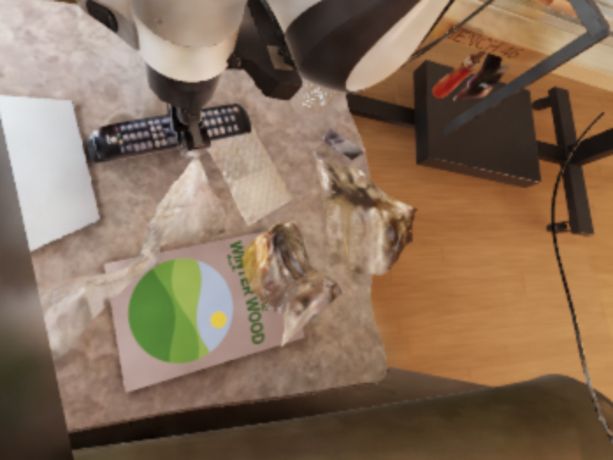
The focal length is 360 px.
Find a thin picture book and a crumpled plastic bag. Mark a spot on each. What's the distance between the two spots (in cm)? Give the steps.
Thin picture book: pixel (155, 341), depth ≈ 43.1 cm
Crumpled plastic bag: pixel (366, 209), depth ≈ 52.0 cm
Difference across the image ≈ 32.2 cm
Depth difference = 52.0 − 43.1 = 8.9 cm
Straight-line distance = √(difference across the image² + depth difference²) = √(32.2² + 8.9²) = 33.4 cm
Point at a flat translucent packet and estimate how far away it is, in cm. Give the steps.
Position in the image: (252, 194)
Edges: (231, 137), (271, 212)
Apparent span = √((271 − 231)² + (212 − 137)²) = 85 px
Real span ≈ 12.3 cm
Distance from the camera = focal length × real span / apparent span = 360 × 12.3 / 85 = 52.1 cm
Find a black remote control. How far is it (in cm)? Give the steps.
Position in the image: (146, 143)
Edges: (127, 121), (134, 156)
Apparent span = √((134 − 127)² + (156 − 121)²) = 36 px
Real span ≈ 4.7 cm
Distance from the camera = focal length × real span / apparent span = 360 × 4.7 / 36 = 47.0 cm
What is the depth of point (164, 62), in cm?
29.1
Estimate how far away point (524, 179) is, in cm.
118.0
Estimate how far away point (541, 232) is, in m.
1.376
